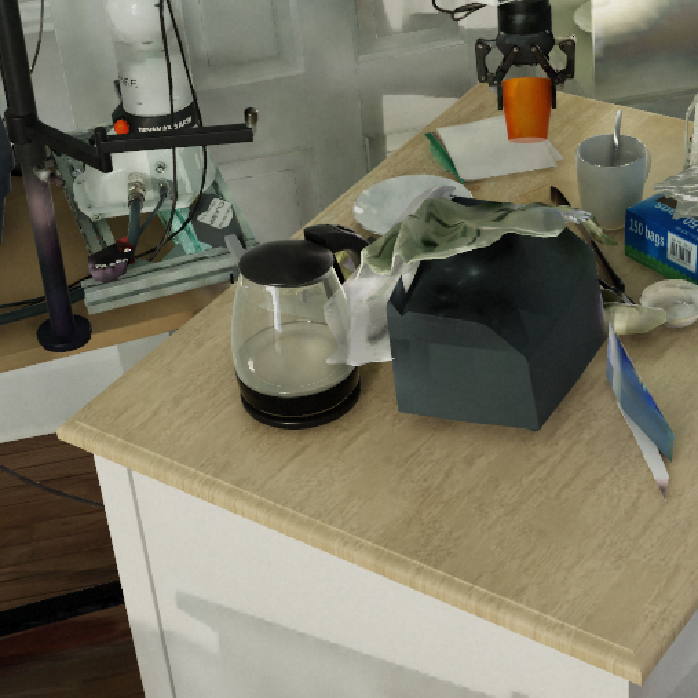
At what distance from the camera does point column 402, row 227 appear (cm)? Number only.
203
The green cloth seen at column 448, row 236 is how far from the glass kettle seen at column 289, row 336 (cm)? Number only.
22
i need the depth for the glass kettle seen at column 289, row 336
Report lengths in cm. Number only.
208
